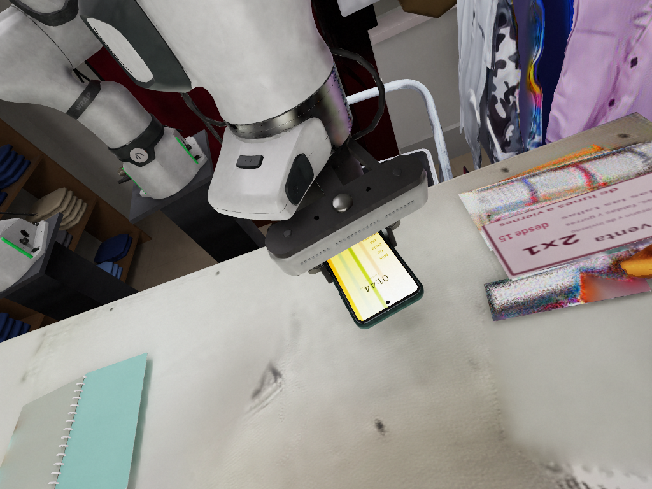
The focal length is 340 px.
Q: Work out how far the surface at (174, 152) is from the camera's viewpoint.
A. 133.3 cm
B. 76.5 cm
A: B
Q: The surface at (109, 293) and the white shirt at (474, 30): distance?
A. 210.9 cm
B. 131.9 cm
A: B
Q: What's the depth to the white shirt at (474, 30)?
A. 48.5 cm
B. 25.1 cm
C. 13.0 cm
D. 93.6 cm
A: D
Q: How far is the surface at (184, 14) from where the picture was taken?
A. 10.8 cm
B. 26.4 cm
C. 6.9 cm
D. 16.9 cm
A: D
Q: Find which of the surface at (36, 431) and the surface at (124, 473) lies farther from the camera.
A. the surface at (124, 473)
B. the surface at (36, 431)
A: B
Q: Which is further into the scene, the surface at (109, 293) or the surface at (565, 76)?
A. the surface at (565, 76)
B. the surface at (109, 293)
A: B
